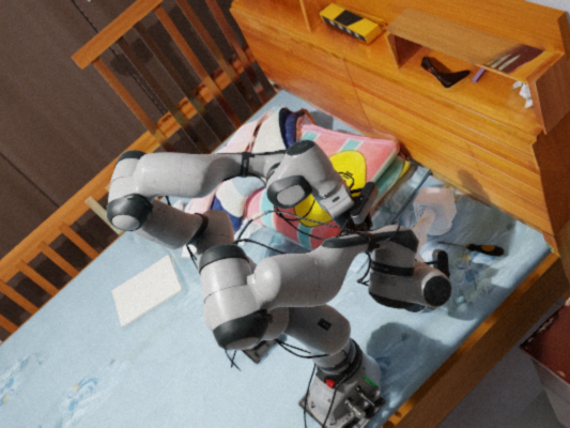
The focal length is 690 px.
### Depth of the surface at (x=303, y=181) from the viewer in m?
1.7 metres.

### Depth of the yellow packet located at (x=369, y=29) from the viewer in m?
2.1 metres.

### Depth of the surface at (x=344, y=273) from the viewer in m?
1.4 metres.

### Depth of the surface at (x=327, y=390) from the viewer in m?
1.8 metres.

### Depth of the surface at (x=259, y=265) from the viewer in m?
1.4 metres.

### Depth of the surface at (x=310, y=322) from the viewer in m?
1.6 metres.

